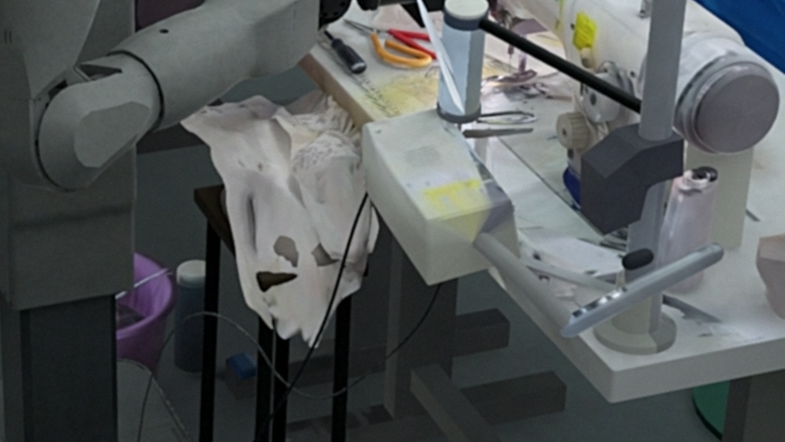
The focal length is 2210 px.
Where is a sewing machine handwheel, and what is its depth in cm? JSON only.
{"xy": [739, 92], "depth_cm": 227.4}
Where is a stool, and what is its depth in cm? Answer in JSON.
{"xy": [341, 407], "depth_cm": 274.5}
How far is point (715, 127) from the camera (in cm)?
228.2
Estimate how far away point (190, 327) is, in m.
3.505
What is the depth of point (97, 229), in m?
2.646
